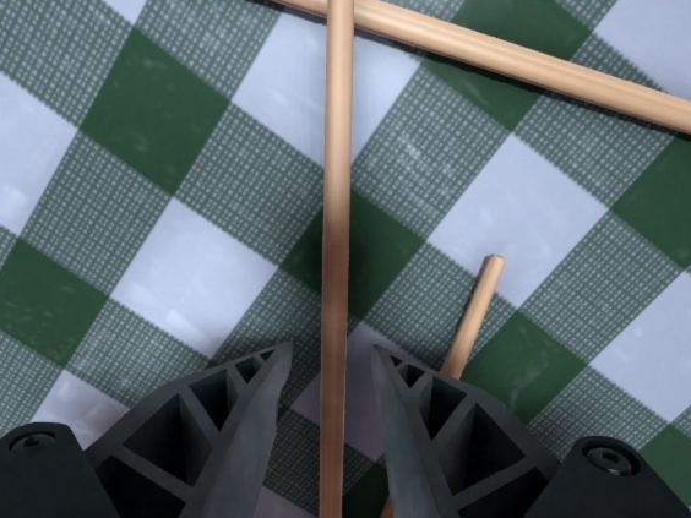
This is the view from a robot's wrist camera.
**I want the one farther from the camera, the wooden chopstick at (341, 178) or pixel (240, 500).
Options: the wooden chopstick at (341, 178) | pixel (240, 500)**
the wooden chopstick at (341, 178)

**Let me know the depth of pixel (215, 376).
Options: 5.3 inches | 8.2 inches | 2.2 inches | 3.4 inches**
3.4 inches

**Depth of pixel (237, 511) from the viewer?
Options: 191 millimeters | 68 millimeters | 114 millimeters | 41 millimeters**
68 millimeters

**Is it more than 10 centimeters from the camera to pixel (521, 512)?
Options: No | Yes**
No

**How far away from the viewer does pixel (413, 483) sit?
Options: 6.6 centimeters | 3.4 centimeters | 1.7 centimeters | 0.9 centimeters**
6.6 centimeters

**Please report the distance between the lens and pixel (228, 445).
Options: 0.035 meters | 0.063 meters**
0.063 meters

